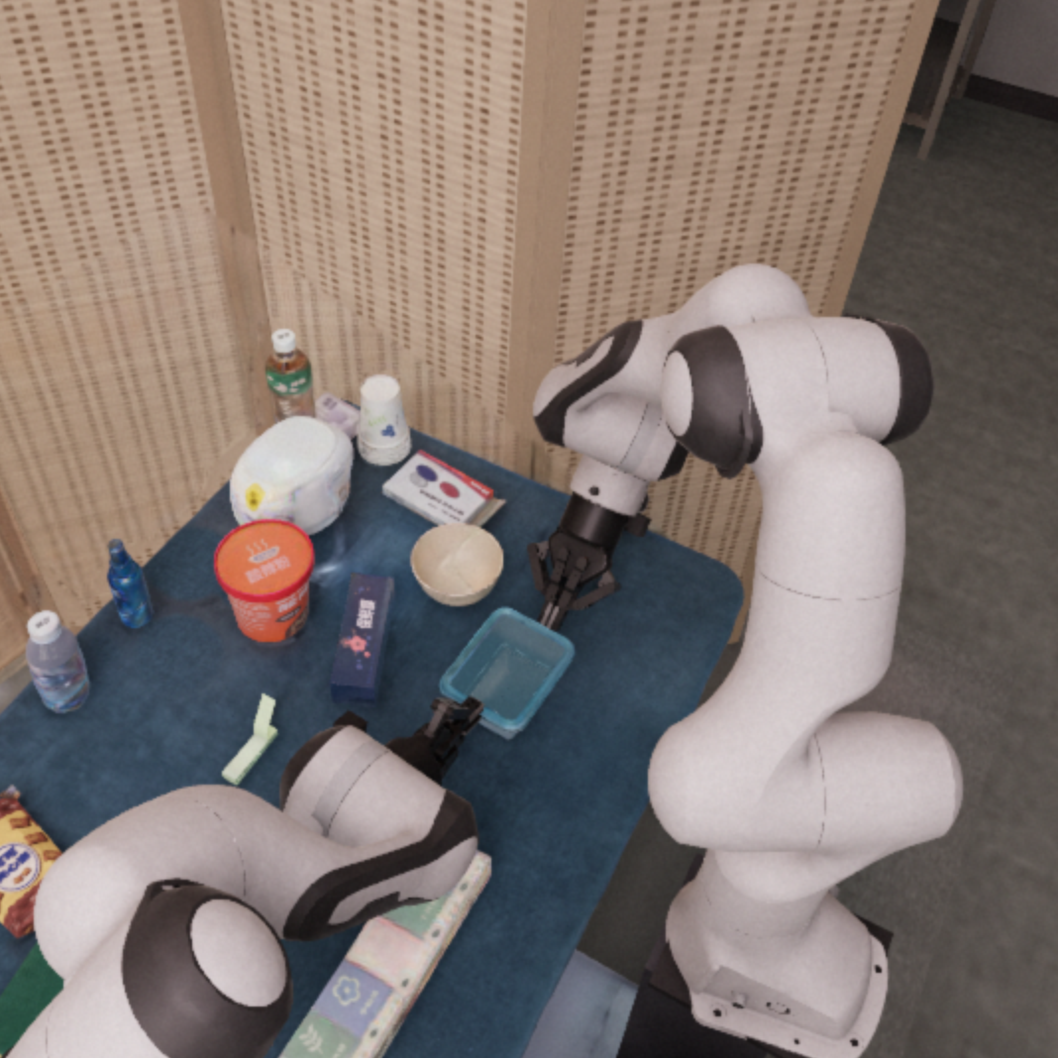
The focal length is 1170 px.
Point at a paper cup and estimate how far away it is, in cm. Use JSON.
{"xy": [377, 426], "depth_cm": 162.2}
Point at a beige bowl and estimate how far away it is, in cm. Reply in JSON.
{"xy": [442, 555], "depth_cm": 152.8}
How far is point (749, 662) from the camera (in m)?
0.918
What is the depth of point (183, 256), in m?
1.801
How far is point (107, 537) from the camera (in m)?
2.138
